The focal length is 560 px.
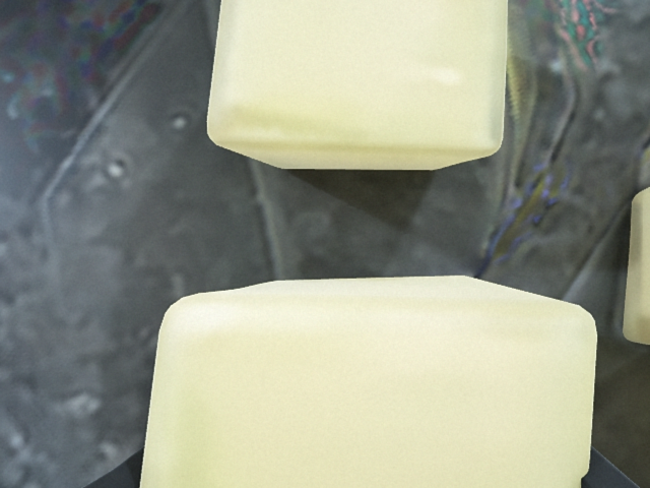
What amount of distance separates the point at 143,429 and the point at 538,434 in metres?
0.157

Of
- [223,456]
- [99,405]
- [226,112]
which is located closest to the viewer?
[223,456]

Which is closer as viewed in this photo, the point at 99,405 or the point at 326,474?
the point at 326,474

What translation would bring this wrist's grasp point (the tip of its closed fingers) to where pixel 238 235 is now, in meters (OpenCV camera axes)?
(-0.041, -0.039, 0.091)

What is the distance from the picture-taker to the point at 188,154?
20.7 cm

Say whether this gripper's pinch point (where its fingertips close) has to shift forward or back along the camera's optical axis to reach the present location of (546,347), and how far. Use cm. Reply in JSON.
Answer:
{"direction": "back", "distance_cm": 3.6}

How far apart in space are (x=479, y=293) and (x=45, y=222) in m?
0.166

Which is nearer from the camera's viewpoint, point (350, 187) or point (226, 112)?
point (226, 112)

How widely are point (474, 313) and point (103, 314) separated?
0.158m

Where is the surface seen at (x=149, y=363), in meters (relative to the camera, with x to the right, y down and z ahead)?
(-0.062, 0.042, 0.200)

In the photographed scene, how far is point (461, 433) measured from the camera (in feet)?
0.249

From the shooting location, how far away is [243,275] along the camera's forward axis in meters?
0.203

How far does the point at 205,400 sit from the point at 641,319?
170 millimetres

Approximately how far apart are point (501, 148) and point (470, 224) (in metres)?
0.031

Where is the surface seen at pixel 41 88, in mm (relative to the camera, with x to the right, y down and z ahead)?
(-105, -57, 208)

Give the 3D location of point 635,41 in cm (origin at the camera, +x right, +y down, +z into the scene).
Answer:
(11.9, -7.8, 21.6)

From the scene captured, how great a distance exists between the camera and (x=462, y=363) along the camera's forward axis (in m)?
0.077

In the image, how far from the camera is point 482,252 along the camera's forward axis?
20.6cm

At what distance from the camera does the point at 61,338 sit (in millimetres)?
200

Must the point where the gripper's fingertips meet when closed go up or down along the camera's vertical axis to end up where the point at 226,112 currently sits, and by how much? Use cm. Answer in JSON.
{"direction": "up", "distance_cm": 6.4}

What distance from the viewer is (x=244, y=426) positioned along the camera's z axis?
74mm

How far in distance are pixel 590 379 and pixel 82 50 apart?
20.5 cm

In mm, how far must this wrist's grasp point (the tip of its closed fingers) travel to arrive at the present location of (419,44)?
80

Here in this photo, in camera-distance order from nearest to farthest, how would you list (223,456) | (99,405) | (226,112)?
1. (223,456)
2. (226,112)
3. (99,405)

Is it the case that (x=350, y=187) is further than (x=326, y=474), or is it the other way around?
(x=350, y=187)

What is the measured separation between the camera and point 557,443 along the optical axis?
7.7 centimetres

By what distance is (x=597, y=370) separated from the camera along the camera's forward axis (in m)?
0.203
